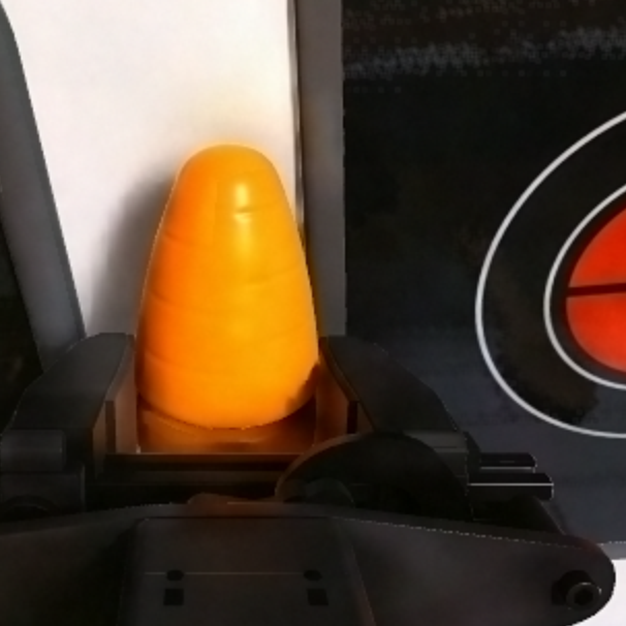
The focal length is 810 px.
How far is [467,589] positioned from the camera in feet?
0.371

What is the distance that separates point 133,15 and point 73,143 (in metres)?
0.029

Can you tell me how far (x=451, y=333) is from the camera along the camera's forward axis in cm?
19.0

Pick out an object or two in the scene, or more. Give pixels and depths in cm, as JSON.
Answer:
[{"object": "orange carrot", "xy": [213, 275], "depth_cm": 13.7}]

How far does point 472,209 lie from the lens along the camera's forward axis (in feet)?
0.568

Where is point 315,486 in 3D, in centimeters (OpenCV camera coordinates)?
(0.0, 2.4, 11.2)

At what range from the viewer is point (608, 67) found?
0.524ft

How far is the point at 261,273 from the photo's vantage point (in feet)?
0.455

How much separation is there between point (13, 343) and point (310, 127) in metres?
0.145

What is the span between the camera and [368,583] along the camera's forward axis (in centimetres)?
11.1

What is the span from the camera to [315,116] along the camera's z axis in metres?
0.158

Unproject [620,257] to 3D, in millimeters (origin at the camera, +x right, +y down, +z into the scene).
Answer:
(65, -12, 184)

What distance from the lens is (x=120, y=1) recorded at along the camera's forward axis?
5.68 inches
